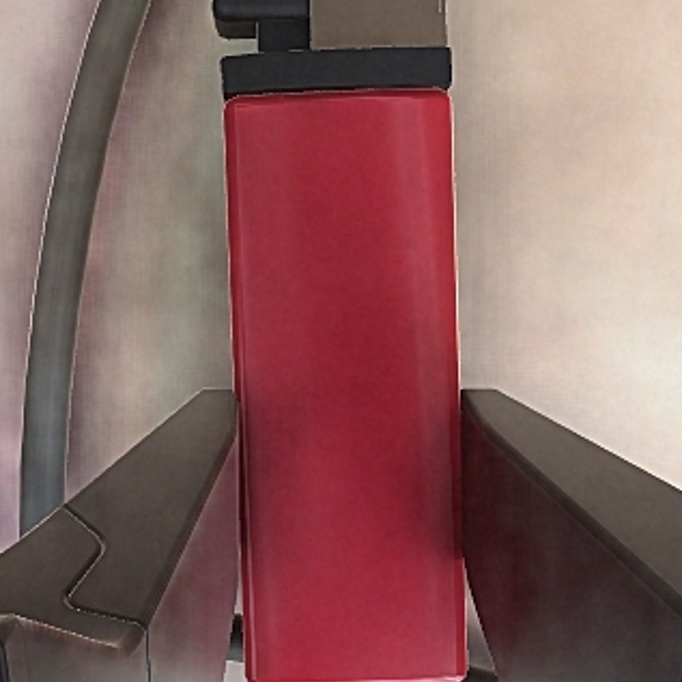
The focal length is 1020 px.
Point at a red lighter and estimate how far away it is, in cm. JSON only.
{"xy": [317, 343], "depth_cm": 10.4}
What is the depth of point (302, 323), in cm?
10.4
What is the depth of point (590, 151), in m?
0.128
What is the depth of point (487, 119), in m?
0.128
